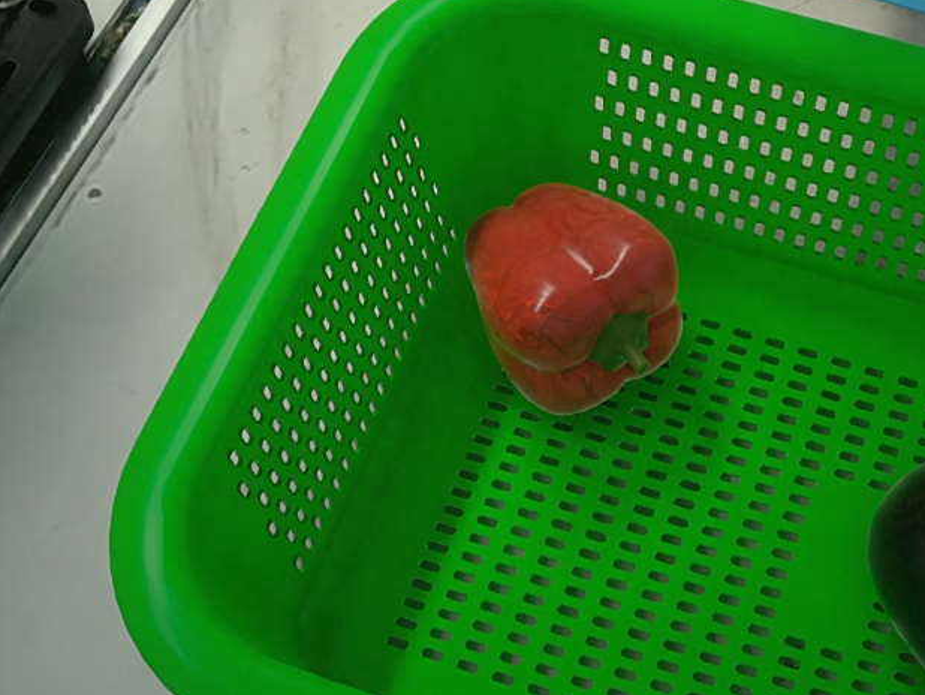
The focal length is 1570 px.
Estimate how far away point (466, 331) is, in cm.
53.8
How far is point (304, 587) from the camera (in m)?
0.483
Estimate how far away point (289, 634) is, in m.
0.471
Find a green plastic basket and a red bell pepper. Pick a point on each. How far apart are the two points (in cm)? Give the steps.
Green plastic basket: at (268, 647), depth ≈ 43.9 cm
Red bell pepper: at (575, 304), depth ≈ 47.6 cm
Offset across the image ≈ 13.0 cm
Depth offset = 47.6 − 43.9 = 3.7 cm
Total distance = √(offset across the image² + depth offset²) = √(13.0² + 3.7²) = 13.5 cm
